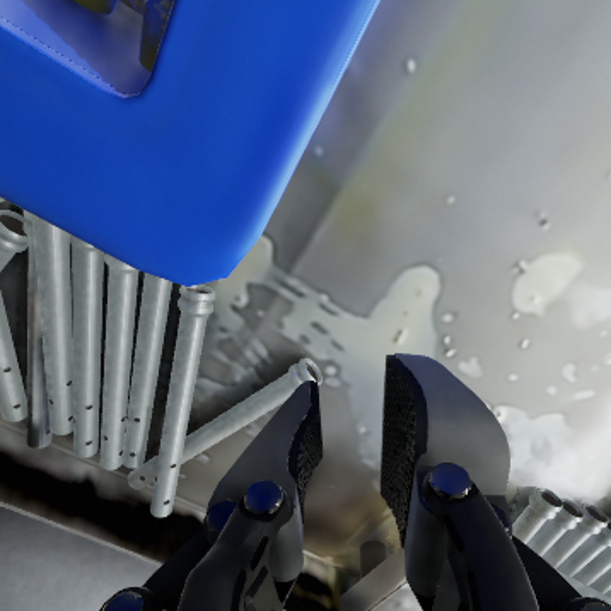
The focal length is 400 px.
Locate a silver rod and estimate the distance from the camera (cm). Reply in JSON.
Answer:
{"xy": [192, 314], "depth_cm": 17.2}

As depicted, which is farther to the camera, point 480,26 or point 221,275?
point 480,26

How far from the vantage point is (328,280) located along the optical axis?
6.98 inches

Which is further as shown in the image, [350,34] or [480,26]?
[480,26]

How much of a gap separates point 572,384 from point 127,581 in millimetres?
320

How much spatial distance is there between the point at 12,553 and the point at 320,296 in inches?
10.86

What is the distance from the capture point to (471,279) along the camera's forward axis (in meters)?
0.17

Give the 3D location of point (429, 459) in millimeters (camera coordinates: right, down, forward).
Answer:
(27, 33, 80)

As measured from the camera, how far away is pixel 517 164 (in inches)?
6.08

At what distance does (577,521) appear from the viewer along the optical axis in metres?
0.20

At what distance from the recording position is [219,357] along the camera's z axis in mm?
196

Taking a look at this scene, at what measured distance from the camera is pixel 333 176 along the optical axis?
0.16 m

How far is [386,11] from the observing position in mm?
143

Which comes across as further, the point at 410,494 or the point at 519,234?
the point at 519,234

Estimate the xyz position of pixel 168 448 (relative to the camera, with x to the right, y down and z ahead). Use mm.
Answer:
(-67, 71, 192)

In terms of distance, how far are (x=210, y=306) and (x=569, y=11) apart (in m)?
0.17

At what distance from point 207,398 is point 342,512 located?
0.11 meters

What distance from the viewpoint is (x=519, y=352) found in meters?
0.18
